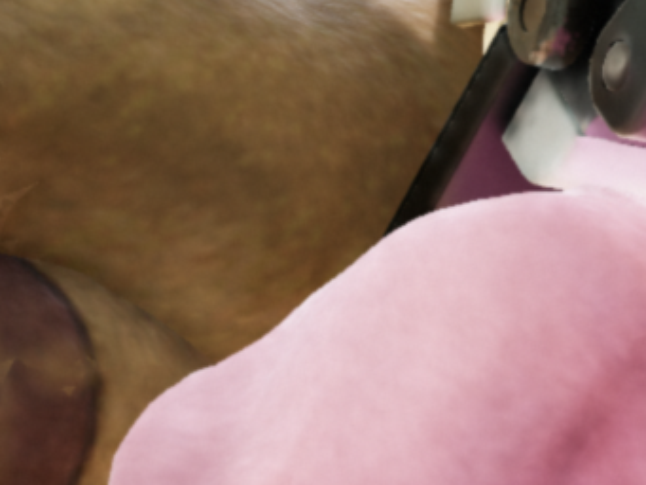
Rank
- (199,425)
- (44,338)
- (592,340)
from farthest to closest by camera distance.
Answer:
(44,338) → (199,425) → (592,340)

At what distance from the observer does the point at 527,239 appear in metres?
0.370

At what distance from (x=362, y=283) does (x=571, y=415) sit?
0.074 feet

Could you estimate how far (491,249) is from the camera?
0.371 meters

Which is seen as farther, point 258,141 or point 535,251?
point 258,141

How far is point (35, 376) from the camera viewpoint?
1.609 feet

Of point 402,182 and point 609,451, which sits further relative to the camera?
point 402,182

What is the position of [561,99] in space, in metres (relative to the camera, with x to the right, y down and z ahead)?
(0.025, -0.015, 0.480)

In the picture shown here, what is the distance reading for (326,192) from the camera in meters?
0.513

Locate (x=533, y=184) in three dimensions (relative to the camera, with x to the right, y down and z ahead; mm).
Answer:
(23, -6, 495)

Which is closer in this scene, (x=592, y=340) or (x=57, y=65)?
(x=592, y=340)

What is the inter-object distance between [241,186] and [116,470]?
0.383ft

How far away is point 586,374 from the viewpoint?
36.9cm

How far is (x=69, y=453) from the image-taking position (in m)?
0.494

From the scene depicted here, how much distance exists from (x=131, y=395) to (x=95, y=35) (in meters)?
0.041

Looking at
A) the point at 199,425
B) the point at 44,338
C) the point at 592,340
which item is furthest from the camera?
the point at 44,338

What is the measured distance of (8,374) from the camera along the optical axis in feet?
1.605

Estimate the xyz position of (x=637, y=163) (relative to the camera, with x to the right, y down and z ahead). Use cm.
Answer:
(3.3, -0.8, 48.0)

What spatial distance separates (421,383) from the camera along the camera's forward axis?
0.372m

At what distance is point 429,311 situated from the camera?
0.374m

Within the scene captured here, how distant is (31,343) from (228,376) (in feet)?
0.318

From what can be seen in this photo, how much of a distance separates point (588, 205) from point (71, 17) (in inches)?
5.59
